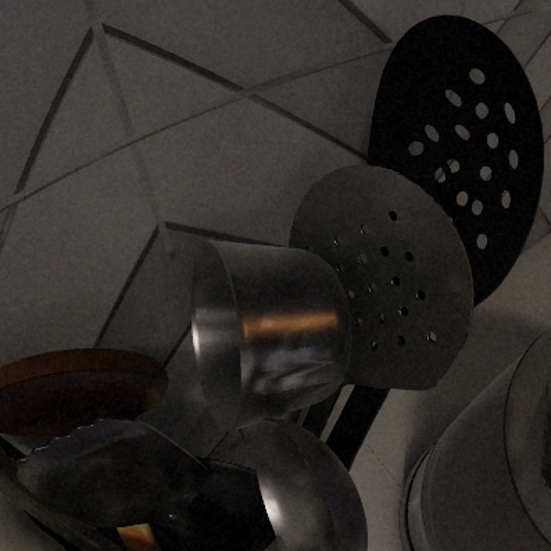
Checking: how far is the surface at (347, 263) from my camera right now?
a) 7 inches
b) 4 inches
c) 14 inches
a) 7 inches
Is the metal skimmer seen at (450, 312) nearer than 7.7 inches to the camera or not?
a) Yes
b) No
a) Yes
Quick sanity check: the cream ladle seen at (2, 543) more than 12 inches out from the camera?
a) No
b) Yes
a) No
